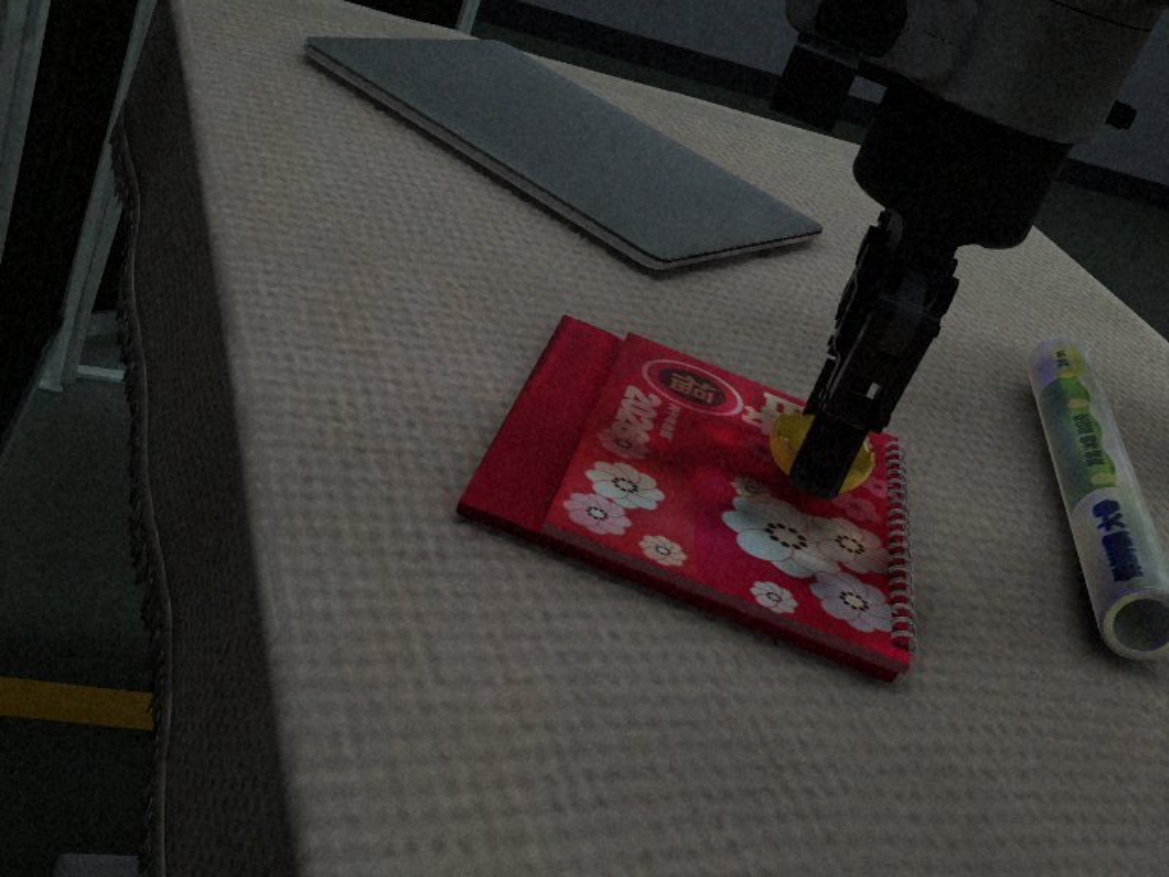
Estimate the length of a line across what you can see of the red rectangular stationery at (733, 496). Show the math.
Actual span ≈ 18.6 cm
Endpoints: (510, 409), (913, 567)
Apparent span = √((913 - 510)² + (567 - 409)²) = 433 px
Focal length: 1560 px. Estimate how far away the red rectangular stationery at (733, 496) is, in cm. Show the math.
Depth = focal length × actual span / apparent span = 1560 × 18.6 / 433 = 67.0 cm
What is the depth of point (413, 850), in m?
0.440
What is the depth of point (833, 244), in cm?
107.5
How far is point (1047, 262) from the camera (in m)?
1.233
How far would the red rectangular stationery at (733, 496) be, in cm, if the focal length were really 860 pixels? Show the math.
Depth = focal length × actual span / apparent span = 860 × 18.6 / 433 = 36.9 cm
